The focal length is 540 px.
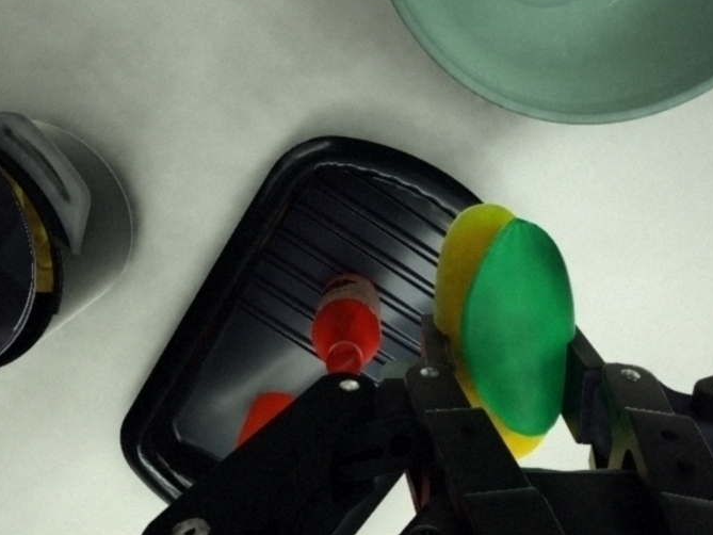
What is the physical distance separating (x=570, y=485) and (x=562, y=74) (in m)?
0.202

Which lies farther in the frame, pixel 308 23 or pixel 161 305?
pixel 161 305

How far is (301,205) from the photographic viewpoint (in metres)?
0.299

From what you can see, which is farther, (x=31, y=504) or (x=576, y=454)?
(x=31, y=504)

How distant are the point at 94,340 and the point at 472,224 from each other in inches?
10.88

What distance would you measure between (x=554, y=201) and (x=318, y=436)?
0.234m

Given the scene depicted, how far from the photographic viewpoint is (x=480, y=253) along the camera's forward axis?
14.0 cm

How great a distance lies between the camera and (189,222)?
31.1cm

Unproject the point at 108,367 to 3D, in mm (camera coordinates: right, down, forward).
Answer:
(-152, 62, 340)

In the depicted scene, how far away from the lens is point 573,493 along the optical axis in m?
0.087

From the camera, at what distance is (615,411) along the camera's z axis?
0.106m

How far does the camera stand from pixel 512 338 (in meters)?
0.137

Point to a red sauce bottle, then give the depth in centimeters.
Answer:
[334,331], 23.4 centimeters

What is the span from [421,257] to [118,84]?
185 mm

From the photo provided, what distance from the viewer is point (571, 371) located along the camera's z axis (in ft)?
0.450

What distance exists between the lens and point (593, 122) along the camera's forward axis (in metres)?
0.196

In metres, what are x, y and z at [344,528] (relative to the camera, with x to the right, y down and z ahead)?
(-0.007, 0.158, 0.323)

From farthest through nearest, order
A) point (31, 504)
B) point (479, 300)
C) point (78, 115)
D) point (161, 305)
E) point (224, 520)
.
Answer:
point (31, 504) → point (161, 305) → point (78, 115) → point (479, 300) → point (224, 520)
